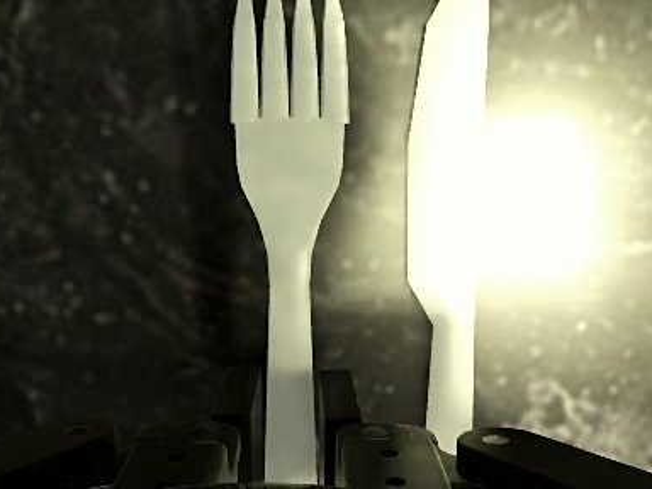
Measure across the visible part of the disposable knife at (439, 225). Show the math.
Real size ≈ 1.5 cm
Edge pixels: (407, 224), (478, 227)
Size in pixels = √((478 - 407)² + (227 - 224)²) = 71 px
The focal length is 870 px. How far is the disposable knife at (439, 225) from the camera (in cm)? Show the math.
Distance from the camera = focal length · real size / size in pixels = 870 · 1.5 / 71 = 18.4 cm
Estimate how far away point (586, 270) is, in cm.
19.5
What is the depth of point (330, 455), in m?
0.145
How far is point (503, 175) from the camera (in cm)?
19.2
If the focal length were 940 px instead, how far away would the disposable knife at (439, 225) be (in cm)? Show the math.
Distance from the camera = focal length · real size / size in pixels = 940 · 1.5 / 71 = 19.9 cm
